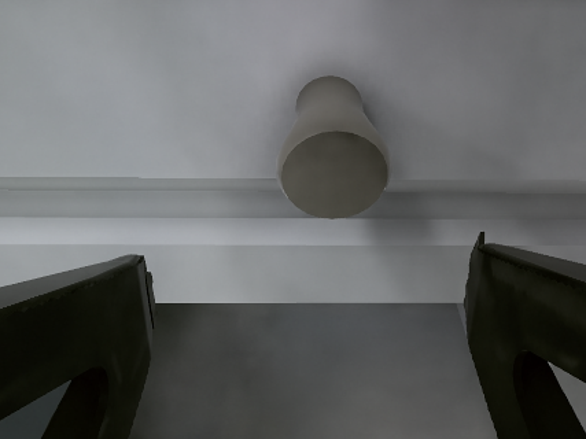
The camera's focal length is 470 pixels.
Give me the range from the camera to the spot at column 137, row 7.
Around 79 millimeters.
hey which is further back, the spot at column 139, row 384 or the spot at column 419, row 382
The spot at column 419, row 382, I'd say.
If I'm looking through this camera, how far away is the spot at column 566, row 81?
About 85 millimeters from the camera.
